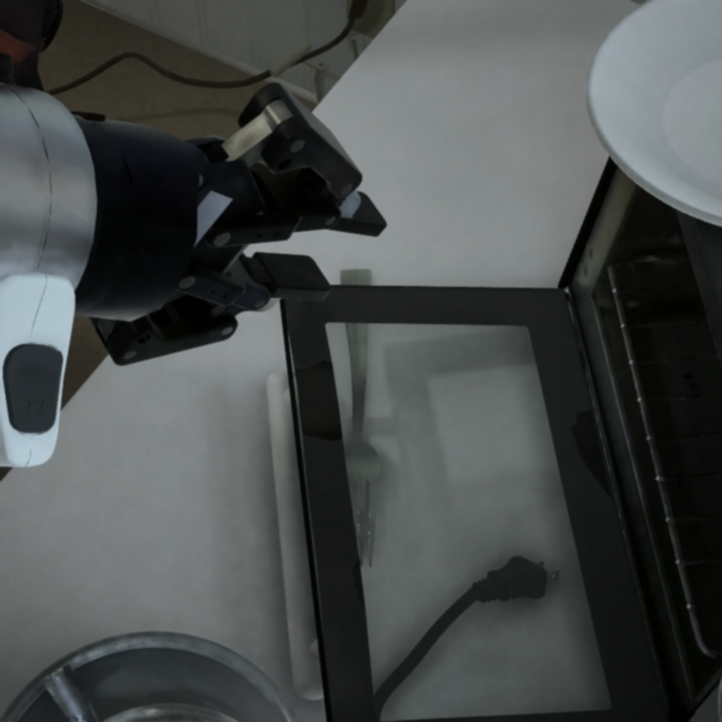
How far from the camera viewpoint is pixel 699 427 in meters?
0.843

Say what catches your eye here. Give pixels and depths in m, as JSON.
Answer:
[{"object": "wire oven rack", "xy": [698, 639], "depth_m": 0.710}]

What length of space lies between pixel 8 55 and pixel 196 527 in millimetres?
389

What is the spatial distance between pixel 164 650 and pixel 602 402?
0.962 feet

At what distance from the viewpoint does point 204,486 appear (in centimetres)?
85.6

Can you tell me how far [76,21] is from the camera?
6.955ft

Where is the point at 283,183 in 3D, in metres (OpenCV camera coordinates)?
(-0.031, -0.071, 0.602)

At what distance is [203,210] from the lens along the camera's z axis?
0.559m

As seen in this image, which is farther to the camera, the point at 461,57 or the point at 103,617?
the point at 461,57

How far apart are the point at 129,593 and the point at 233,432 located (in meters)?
0.115

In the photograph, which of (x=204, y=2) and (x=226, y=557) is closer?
(x=226, y=557)

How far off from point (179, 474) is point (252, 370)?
8.1 centimetres

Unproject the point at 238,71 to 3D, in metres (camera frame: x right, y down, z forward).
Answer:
(-0.170, -0.400, 2.065)

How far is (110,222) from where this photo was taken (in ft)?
1.666

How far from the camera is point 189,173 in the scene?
0.540m

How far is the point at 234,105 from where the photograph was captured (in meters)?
2.029

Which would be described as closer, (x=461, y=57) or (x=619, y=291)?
(x=619, y=291)

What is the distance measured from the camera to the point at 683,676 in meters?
0.745
